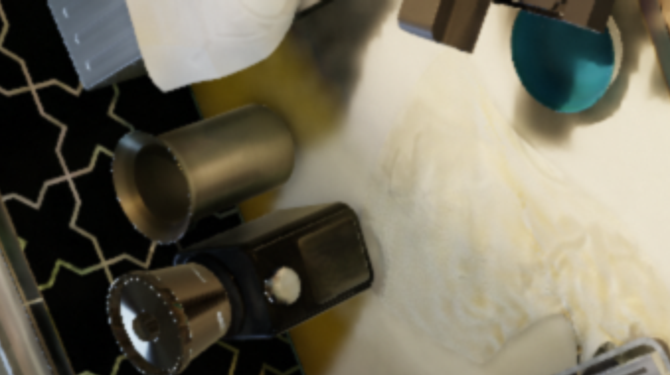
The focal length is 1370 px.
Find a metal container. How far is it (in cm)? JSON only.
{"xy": [198, 154], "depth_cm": 152.9}
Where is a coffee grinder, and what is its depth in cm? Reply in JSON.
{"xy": [279, 285], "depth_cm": 148.5}
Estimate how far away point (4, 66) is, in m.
1.539
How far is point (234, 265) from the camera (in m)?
1.510
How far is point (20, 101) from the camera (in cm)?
154.5
